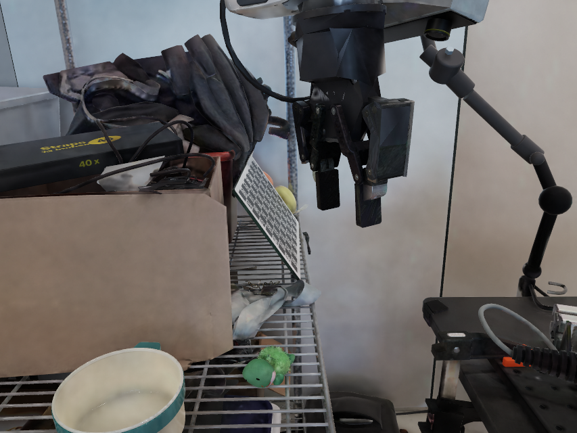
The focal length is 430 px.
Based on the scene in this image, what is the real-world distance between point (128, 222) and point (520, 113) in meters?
1.033

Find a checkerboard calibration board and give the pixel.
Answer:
(247, 189)

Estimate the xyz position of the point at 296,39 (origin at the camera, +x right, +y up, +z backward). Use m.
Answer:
(0.006, 0.146, -0.359)

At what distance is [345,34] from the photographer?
323 millimetres

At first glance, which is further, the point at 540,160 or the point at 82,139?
the point at 82,139

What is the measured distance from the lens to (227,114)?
0.865 meters

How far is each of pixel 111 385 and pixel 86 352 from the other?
8.7cm

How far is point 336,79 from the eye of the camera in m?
0.351

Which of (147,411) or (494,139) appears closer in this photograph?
(147,411)

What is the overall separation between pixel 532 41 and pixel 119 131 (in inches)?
39.43

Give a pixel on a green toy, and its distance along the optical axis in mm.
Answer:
(271, 365), 524 mm

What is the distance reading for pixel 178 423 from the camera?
43.4 cm

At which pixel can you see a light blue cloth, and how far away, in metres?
(258, 308), 0.646 metres

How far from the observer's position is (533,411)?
0.413m

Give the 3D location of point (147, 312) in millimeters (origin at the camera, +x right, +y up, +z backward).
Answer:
(-189, -127, -574)

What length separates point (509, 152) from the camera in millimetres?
1177

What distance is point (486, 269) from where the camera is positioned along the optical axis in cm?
128.7

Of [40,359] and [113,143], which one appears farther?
[113,143]

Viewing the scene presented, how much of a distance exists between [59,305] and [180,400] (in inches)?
9.59

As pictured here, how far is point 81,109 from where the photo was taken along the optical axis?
839 mm
